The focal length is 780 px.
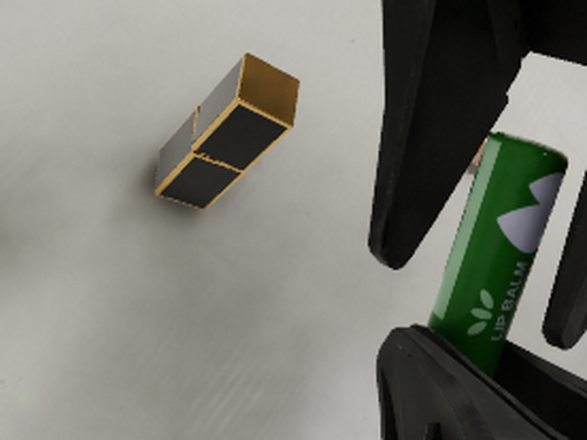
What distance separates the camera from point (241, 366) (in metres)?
0.320

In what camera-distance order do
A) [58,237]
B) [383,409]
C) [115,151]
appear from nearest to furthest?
[383,409], [58,237], [115,151]

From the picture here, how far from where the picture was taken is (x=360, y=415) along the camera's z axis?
1.114 ft

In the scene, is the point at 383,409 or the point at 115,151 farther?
the point at 115,151

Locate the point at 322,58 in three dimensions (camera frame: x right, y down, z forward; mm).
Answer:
(16, -85, 423)

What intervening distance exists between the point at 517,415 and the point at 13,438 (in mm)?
190

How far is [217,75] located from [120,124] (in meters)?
0.060

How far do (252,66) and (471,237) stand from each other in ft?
0.460

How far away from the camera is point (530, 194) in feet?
0.538

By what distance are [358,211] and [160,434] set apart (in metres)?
0.152

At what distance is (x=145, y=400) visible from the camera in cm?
29.4

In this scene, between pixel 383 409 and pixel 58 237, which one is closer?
pixel 383 409

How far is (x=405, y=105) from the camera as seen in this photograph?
185 mm

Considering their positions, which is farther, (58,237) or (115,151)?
(115,151)

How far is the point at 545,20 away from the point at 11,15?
21.8 cm

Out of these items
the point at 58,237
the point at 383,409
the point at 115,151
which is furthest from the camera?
the point at 115,151

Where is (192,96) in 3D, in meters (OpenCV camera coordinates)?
(-0.044, -0.055, 0.366)

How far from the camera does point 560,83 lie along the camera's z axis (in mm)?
550

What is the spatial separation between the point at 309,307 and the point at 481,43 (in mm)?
178

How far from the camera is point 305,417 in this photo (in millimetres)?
325

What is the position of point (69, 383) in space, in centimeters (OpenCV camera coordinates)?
(-7.6, 5.7, 28.3)

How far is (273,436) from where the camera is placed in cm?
31.4

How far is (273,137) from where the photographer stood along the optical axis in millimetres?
291
